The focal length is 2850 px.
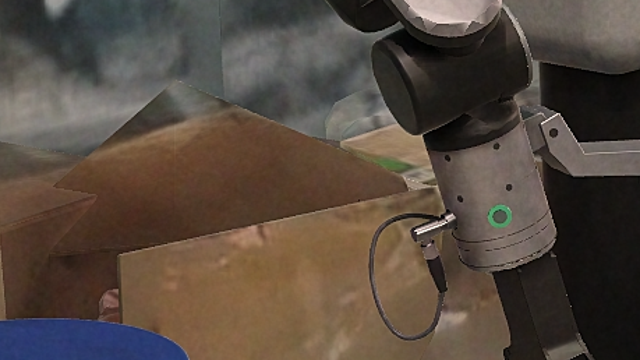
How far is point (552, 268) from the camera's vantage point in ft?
5.38

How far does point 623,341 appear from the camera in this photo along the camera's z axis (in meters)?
2.20

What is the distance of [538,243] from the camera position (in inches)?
64.04

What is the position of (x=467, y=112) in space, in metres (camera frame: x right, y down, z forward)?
(0.083, -0.038, 1.604)

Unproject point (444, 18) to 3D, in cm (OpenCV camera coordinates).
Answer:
(6.8, -8.8, 155.9)

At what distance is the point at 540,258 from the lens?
1636mm

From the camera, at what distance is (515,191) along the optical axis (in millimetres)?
1613

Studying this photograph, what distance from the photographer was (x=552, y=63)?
2.17 meters

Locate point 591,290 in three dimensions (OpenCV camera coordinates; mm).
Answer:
(208, 85, 2201)

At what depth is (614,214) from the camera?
85.74 inches

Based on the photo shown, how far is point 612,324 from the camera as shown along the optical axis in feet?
7.22

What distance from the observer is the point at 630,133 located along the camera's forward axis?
216.0cm
